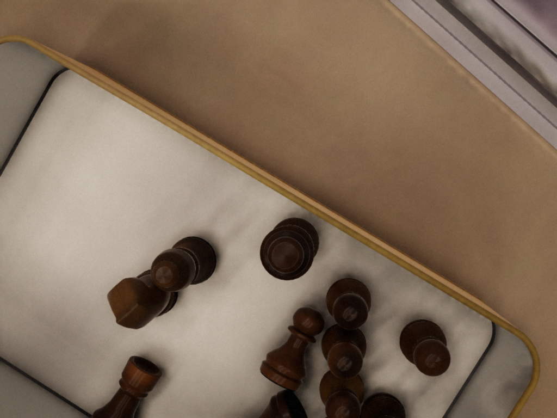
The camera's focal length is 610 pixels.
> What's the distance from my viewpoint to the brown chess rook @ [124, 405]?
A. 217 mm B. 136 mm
A
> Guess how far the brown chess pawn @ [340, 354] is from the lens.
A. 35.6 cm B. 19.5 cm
B
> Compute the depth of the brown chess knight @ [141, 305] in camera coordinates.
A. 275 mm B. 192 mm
B
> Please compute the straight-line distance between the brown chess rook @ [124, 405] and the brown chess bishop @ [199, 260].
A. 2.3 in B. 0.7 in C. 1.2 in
A
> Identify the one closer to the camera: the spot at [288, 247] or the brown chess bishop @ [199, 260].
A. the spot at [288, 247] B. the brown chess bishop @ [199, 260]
A
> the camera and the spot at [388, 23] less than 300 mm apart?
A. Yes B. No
A
